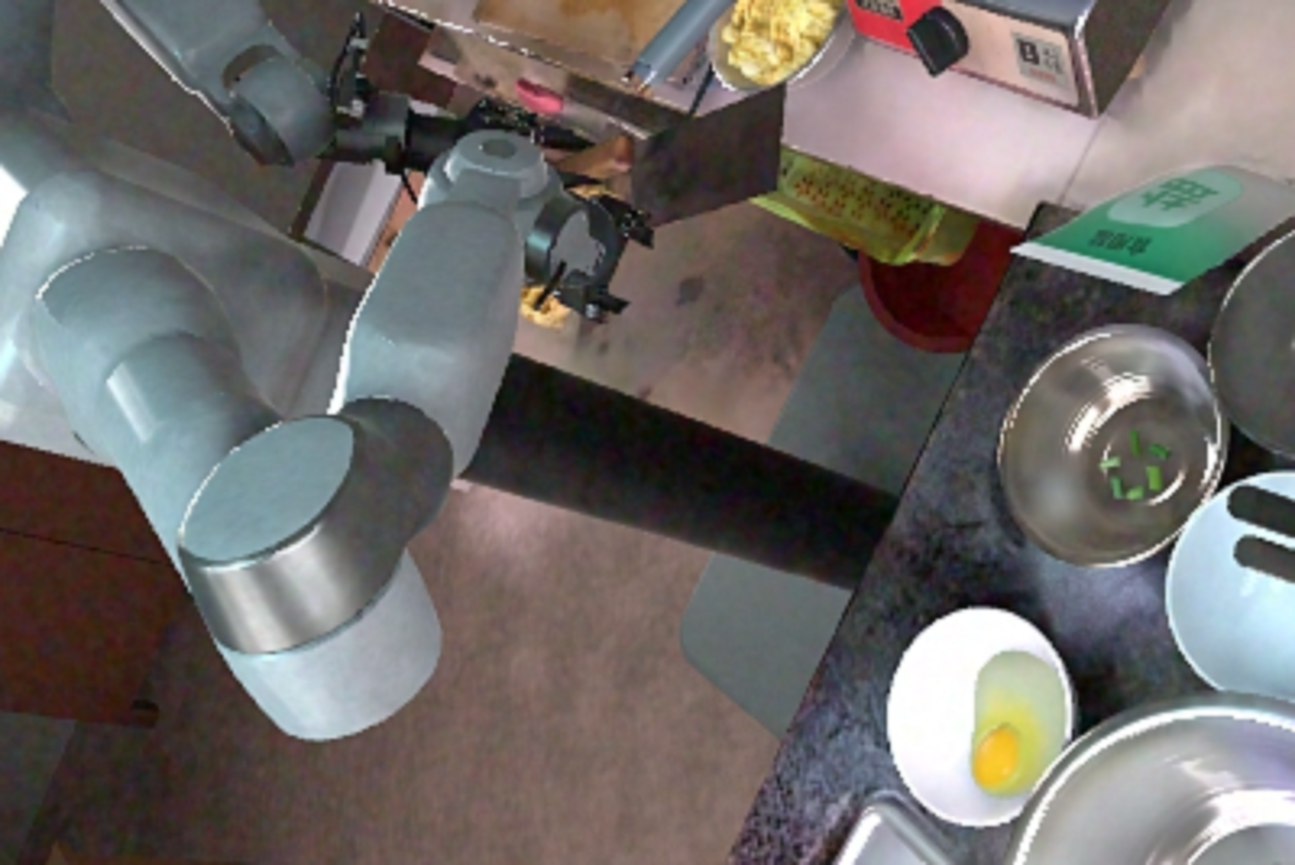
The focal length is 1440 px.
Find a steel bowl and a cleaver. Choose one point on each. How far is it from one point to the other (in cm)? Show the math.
Steel bowl: at (1076, 516), depth ≈ 100.6 cm
Cleaver: at (684, 183), depth ≈ 126.1 cm
Gap in the image plane ≈ 38.6 cm
Depth gap = 126.1 − 100.6 = 25.5 cm
Total distance = √(gap in the image plane² + depth gap²) = √(38.6² + 25.5²) = 46.3 cm
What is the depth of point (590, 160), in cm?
133.8
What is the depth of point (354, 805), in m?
2.91
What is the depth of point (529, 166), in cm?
89.0
